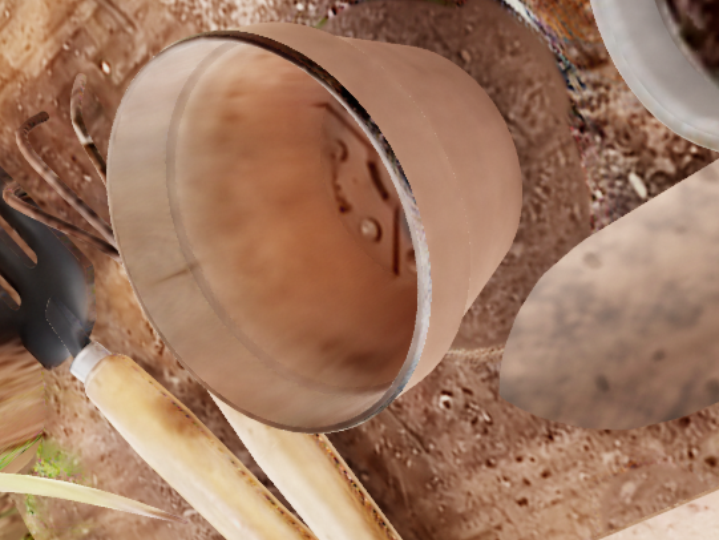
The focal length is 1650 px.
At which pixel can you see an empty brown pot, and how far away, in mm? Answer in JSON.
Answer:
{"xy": [287, 279], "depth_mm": 510}

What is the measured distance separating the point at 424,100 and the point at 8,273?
251 millimetres

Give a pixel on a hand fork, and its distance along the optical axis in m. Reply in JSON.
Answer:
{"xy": [69, 283], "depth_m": 0.614}

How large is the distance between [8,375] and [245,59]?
214 millimetres

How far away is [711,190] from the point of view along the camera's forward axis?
16.80 inches

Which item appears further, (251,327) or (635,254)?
(251,327)

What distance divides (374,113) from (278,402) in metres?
0.102

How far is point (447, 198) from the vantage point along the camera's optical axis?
423mm

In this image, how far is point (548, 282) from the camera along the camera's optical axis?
0.472 metres

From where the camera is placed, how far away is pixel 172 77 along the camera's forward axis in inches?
18.46

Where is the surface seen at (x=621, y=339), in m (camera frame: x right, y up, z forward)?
(0.075, -0.020, 0.467)

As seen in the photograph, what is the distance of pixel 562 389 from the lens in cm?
48.6

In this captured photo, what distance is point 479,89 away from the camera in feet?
1.547

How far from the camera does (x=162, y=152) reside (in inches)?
19.29

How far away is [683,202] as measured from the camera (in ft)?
1.422

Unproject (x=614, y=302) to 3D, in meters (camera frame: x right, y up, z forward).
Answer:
(0.072, -0.009, 0.464)

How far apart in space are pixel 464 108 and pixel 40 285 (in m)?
0.230
